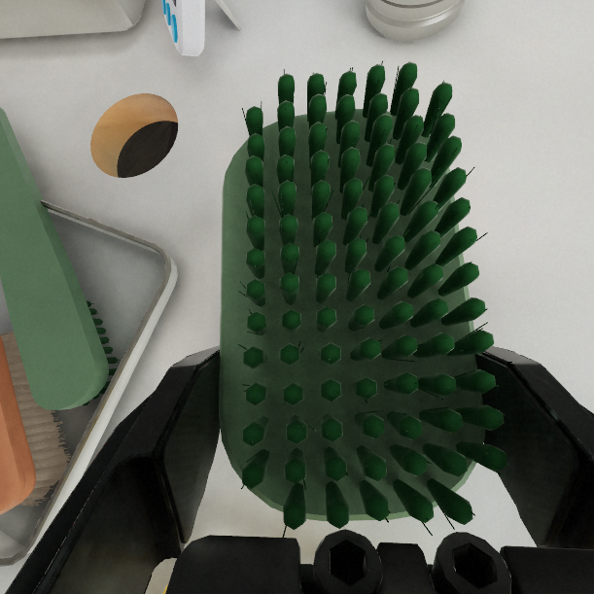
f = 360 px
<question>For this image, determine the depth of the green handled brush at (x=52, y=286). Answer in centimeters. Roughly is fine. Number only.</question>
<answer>18</answer>
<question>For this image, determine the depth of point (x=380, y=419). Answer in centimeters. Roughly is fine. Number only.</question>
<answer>7</answer>
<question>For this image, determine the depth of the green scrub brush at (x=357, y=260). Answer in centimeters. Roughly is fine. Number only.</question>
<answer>8</answer>
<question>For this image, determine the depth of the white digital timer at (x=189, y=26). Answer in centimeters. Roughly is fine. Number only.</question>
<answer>19</answer>
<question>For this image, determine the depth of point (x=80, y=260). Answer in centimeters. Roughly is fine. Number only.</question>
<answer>21</answer>
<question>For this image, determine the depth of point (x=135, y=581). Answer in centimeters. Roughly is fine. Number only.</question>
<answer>6</answer>
